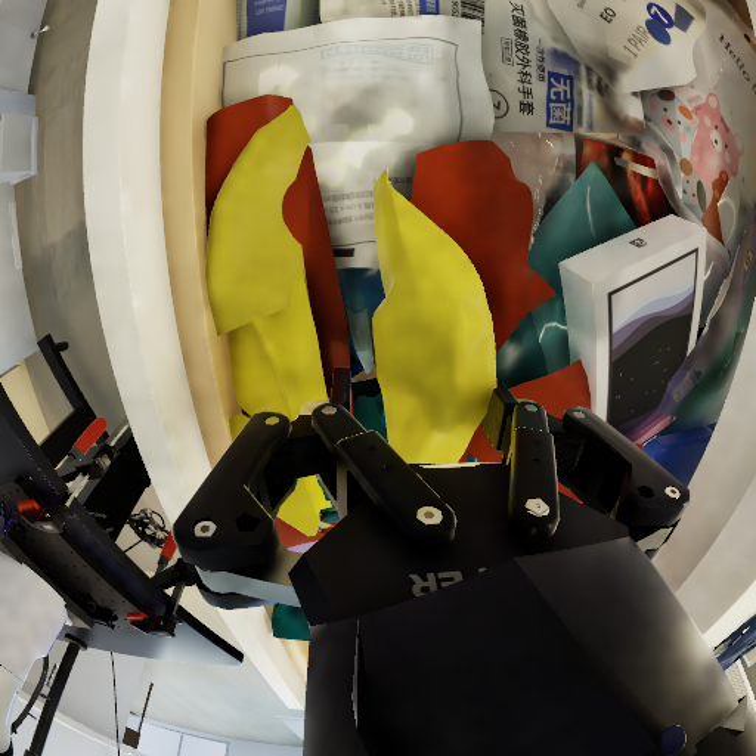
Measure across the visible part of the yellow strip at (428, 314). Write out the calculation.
Physical size: about 4.8 cm
Opposite edges: (372, 318), (490, 311)
Apparent size = sqrt((490 - 372)^2 + (318 - 311)^2) = 118 px
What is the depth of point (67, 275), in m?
0.86
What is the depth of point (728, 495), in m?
0.15
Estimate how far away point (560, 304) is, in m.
0.20
